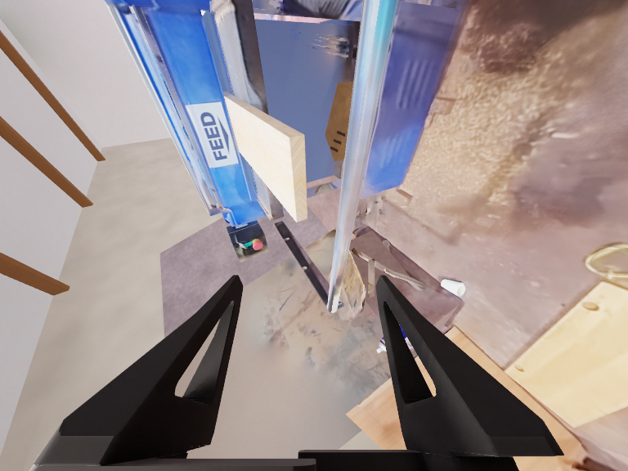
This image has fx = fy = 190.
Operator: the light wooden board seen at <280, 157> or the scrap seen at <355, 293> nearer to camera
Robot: I'd say the light wooden board.
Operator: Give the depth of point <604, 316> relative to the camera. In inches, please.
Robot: The camera is 24.2 inches from point <604, 316>.
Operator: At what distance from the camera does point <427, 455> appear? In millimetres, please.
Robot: Roughly 74 millimetres from the viewpoint.
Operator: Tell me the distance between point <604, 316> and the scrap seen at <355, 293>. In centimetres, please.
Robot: Around 92.2 centimetres.
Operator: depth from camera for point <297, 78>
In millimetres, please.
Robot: Around 756 millimetres.
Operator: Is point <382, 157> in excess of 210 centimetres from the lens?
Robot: no
